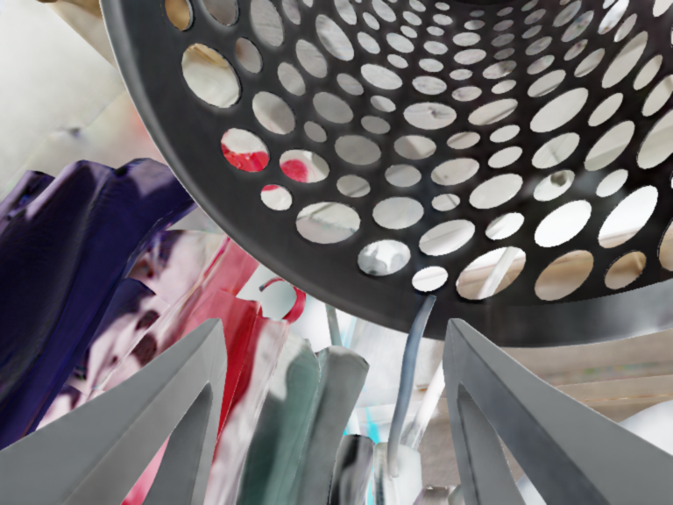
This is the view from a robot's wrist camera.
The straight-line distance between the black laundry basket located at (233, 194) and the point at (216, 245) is 23.3cm.
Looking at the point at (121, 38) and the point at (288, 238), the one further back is the point at (288, 238).
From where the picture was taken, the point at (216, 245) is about 58.2cm away.
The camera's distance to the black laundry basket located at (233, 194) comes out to 36.1cm.
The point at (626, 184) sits 40.9cm from the camera.
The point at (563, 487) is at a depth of 6.0cm.
